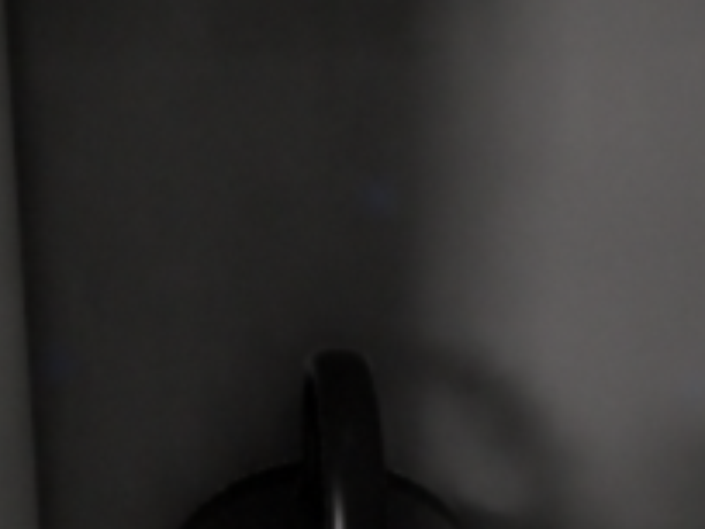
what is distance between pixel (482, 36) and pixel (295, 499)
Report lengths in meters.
roughly 0.115 m
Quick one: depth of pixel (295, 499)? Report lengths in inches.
roughly 10.6 in
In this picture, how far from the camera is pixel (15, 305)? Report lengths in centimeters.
roughly 25.8 cm
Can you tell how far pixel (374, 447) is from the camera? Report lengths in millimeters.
roughly 227 mm
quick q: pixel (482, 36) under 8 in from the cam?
no
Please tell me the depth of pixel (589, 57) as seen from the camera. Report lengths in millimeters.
roughly 276 mm
